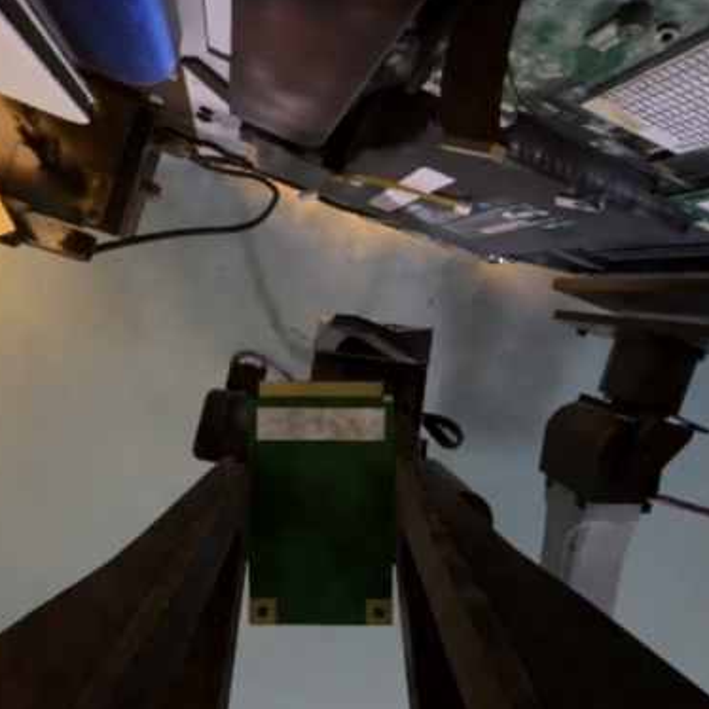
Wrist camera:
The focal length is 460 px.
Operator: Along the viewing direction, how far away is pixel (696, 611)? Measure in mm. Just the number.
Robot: 708
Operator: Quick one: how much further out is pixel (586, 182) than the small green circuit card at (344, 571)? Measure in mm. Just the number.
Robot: 59
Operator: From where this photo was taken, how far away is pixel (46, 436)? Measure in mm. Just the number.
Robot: 423
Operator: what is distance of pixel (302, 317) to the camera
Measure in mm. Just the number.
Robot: 471
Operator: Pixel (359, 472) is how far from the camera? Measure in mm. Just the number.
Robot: 98
